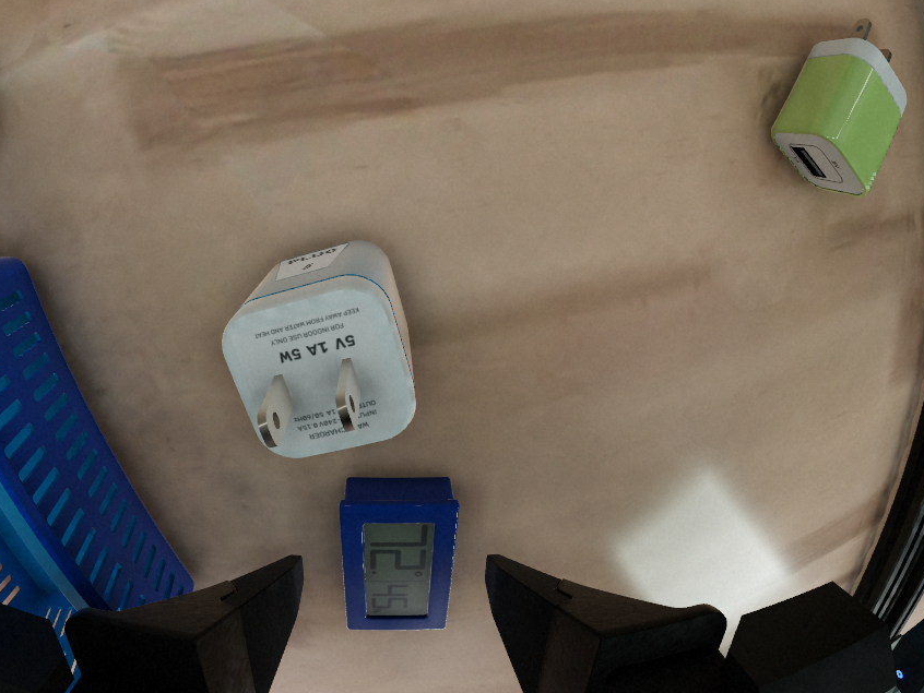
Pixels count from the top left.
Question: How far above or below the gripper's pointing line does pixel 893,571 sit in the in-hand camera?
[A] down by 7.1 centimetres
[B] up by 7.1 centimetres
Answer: [A] down by 7.1 centimetres

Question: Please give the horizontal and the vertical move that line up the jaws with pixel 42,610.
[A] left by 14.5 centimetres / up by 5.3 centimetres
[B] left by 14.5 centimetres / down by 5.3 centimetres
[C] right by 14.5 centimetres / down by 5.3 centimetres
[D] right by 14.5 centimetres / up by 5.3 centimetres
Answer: [B] left by 14.5 centimetres / down by 5.3 centimetres

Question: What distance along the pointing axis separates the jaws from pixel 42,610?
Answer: 0.8 centimetres

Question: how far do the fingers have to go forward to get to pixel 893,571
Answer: 0.8 centimetres

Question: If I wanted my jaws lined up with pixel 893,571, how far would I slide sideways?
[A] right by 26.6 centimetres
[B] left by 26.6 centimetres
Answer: [A] right by 26.6 centimetres

